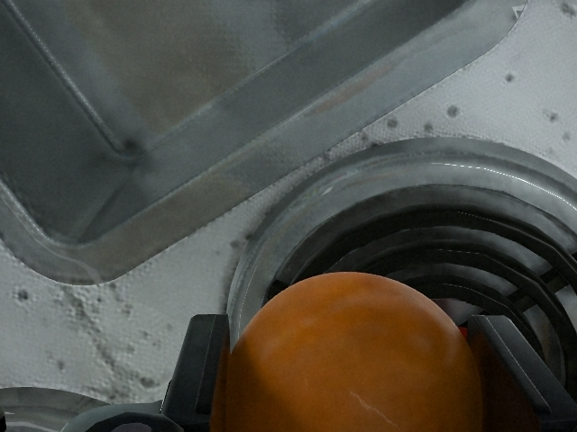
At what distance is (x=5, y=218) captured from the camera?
252 millimetres

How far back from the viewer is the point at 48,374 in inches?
10.81

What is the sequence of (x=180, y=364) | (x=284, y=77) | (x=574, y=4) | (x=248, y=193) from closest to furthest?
1. (x=180, y=364)
2. (x=574, y=4)
3. (x=248, y=193)
4. (x=284, y=77)

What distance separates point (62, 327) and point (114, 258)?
0.035 metres

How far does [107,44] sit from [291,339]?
0.711ft

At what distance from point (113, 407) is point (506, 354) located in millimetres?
54

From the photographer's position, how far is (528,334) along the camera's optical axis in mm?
232

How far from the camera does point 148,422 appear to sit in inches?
3.36

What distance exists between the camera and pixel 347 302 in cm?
11.4

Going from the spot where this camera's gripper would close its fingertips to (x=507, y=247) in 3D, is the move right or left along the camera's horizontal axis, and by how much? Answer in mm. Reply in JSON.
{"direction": "right", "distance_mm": 56}

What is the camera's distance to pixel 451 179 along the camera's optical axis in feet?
0.734

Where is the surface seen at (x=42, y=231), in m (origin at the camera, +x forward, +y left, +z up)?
(0.253, 0.080, -0.005)

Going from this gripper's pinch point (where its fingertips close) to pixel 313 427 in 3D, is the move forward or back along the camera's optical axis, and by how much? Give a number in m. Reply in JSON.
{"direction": "back", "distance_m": 0.025}

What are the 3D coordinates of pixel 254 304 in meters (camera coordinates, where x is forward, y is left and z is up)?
(0.244, 0.011, -0.028)

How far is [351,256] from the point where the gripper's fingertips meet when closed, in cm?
11.0

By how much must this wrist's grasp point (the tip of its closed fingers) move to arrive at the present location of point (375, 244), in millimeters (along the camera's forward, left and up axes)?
(107, -17, 16)

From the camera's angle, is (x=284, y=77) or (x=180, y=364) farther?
(x=284, y=77)

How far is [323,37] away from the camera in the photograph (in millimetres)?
288

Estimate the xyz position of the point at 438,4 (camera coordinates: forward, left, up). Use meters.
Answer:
(0.232, -0.045, 0.063)

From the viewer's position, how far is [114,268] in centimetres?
25.6

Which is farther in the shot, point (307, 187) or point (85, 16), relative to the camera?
point (85, 16)

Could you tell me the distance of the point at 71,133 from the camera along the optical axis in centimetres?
29.3

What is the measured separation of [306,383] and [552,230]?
5.80 inches

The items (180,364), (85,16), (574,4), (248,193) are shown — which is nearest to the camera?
(180,364)

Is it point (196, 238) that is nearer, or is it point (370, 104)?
point (370, 104)

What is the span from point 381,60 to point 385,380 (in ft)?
0.444
